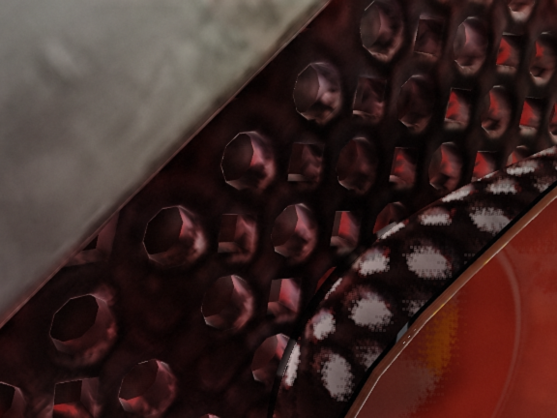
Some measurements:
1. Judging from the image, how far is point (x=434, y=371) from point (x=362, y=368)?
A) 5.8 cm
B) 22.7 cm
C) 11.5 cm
C
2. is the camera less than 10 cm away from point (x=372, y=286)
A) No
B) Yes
A
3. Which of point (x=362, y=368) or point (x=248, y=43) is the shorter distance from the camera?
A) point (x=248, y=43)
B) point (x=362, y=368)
B
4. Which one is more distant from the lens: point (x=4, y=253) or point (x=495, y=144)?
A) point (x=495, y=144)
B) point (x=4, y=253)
A
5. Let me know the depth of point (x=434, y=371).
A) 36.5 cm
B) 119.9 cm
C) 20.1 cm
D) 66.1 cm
C
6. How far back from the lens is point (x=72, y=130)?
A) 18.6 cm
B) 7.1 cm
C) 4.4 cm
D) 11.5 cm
D
